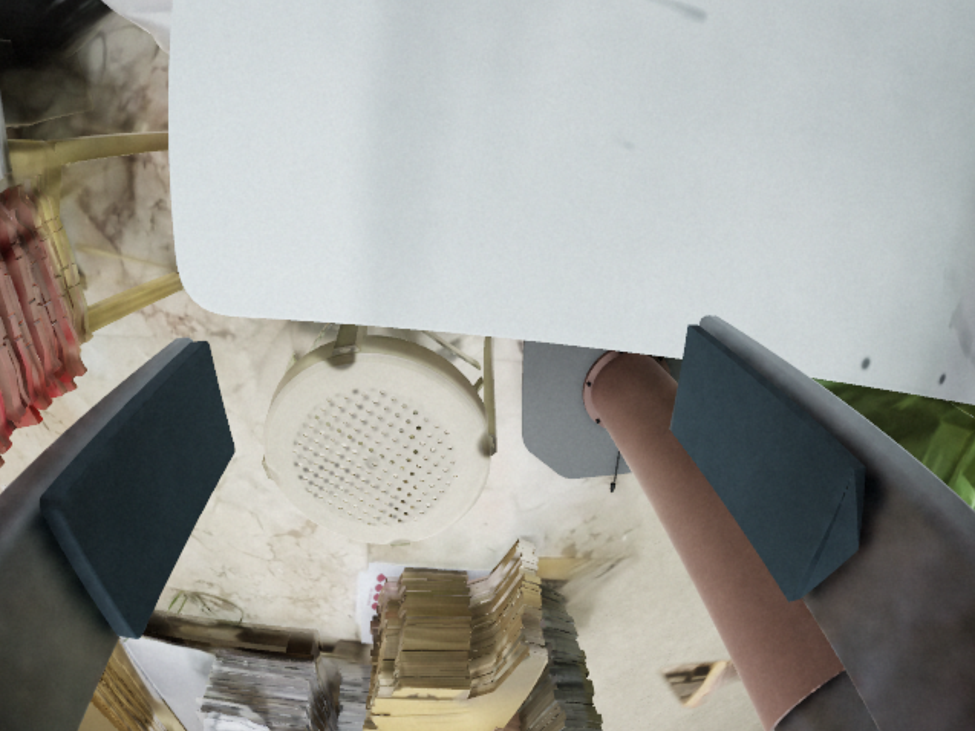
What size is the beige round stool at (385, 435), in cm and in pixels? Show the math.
Real size ≈ 30.5 cm
Edge pixels: (265, 424), (497, 446)
Apparent size = sqrt((497 - 265)^2 + (446 - 424)^2) = 233 px
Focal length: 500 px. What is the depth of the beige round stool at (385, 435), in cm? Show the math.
Depth = focal length * real size / apparent size = 500 * 30.5 / 233 = 65.5 cm
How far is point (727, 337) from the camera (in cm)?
6.9
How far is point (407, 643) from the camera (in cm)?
113.2
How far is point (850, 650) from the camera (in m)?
0.038
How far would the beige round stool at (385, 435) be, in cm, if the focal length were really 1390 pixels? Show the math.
Depth = focal length * real size / apparent size = 1390 * 30.5 / 233 = 182.0 cm
